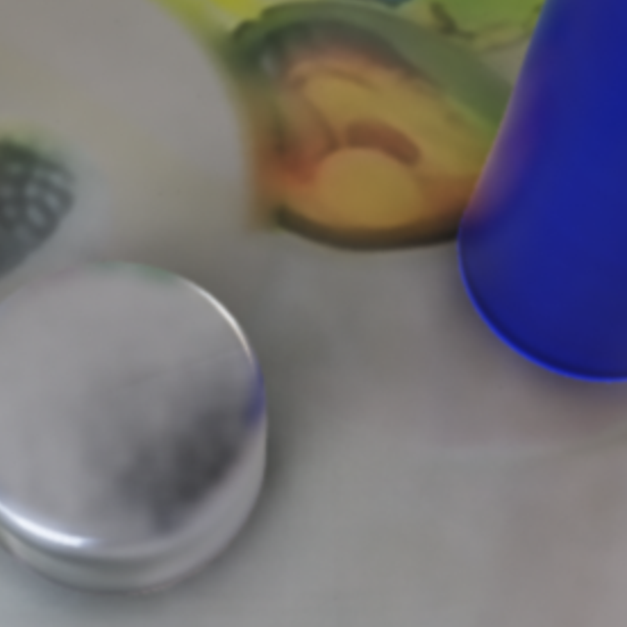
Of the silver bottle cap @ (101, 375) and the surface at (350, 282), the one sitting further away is the surface at (350, 282).
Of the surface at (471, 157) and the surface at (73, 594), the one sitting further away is the surface at (471, 157).
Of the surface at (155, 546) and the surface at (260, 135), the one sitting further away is the surface at (260, 135).
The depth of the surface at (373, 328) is 30.4 centimeters.
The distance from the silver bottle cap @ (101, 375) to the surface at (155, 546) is 3.9 centimeters.
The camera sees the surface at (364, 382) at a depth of 29.7 centimeters.
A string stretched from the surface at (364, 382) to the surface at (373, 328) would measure 1.6 centimeters.
